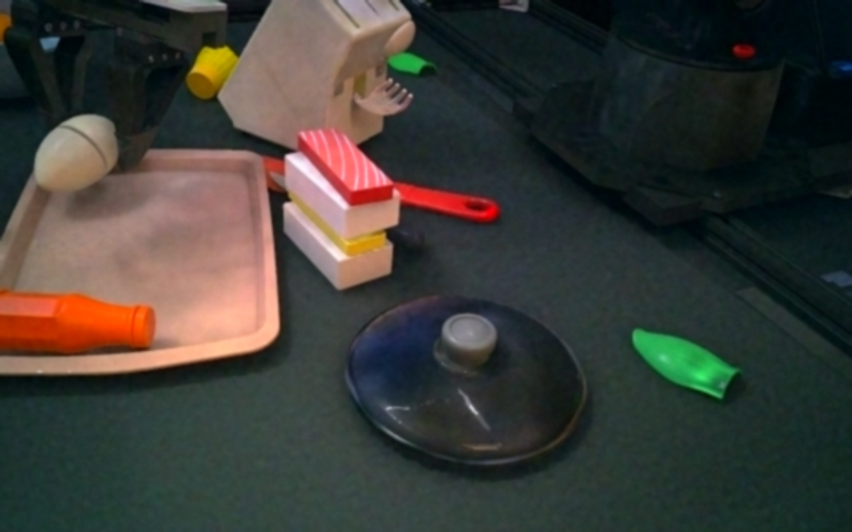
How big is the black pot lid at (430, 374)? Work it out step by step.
Actual size ≈ 11.8 cm
Edges: (346, 358), (584, 406)
Size in pixels = sqrt((584 - 346)^2 + (406 - 358)^2) = 243 px
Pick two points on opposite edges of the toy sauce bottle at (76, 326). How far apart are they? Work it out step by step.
Actual size ≈ 2.8 cm
Edges: (75, 352), (78, 294)
Size in pixels = sqrt((78 - 75)^2 + (352 - 294)^2) = 58 px
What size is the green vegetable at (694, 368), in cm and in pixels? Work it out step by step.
Actual size ≈ 5.5 cm
Edges: (632, 337), (728, 385)
Size in pixels = sqrt((728 - 632)^2 + (385 - 337)^2) = 107 px
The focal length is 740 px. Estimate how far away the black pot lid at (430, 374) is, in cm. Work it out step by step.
Distance from the camera = focal length * actual size / size in pixels = 740 * 11.8 / 243 = 35.9 cm
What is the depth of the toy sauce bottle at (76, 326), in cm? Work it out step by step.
Distance from the camera = focal length * actual size / size in pixels = 740 * 2.8 / 58 = 35.7 cm
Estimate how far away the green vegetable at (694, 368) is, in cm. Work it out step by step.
Distance from the camera = focal length * actual size / size in pixels = 740 * 5.5 / 107 = 38.0 cm
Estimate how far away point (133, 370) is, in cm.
34.3
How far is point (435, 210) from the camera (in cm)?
50.1
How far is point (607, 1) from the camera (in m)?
0.859
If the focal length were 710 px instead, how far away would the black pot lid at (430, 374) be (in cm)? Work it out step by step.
Distance from the camera = focal length * actual size / size in pixels = 710 * 11.8 / 243 = 34.5 cm
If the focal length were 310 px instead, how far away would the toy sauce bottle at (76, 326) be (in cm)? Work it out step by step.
Distance from the camera = focal length * actual size / size in pixels = 310 * 2.8 / 58 = 15.0 cm
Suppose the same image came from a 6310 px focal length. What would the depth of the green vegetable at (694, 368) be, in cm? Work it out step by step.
Distance from the camera = focal length * actual size / size in pixels = 6310 * 5.5 / 107 = 324.3 cm
